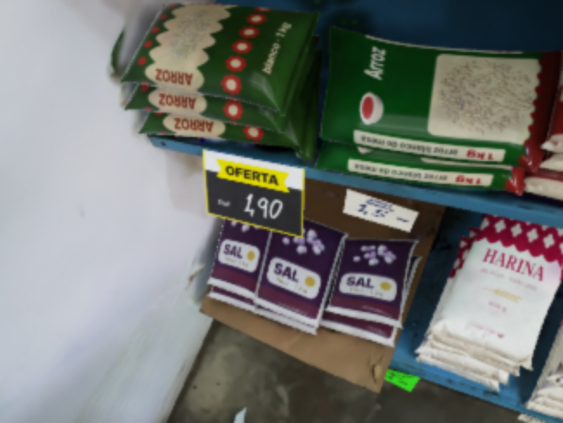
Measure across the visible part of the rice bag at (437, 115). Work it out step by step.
Actual size ≈ 13.0 cm
Edge pixels: (433, 159), (445, 48)
Size in pixels = √((445 − 433)² + (159 − 48)²) = 112 px
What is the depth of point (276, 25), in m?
0.628
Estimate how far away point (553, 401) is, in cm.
80.1
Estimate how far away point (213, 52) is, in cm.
62.8
